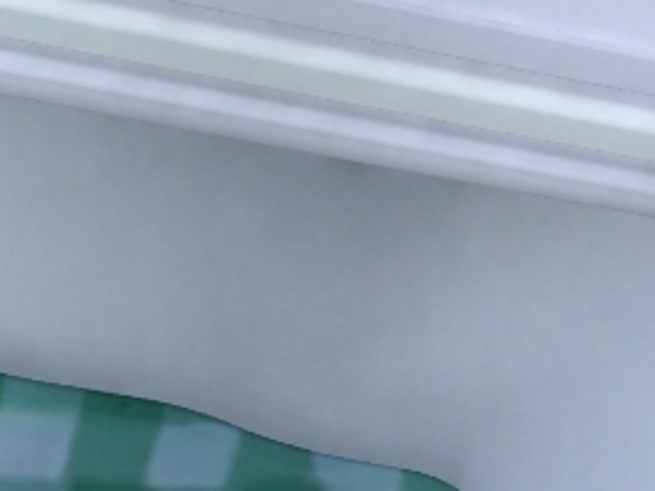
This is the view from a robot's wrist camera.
1. Is the surface at <143, 325> or is the surface at <455, 126> the farther one from the camera?
surface at <143, 325>
2. distance the surface at <440, 60> and the surface at <521, 236>
(Unit: cm)
58.1
3. Compared with the surface at <440, 60>, is the surface at <550, 472> farther from the camera?
Yep
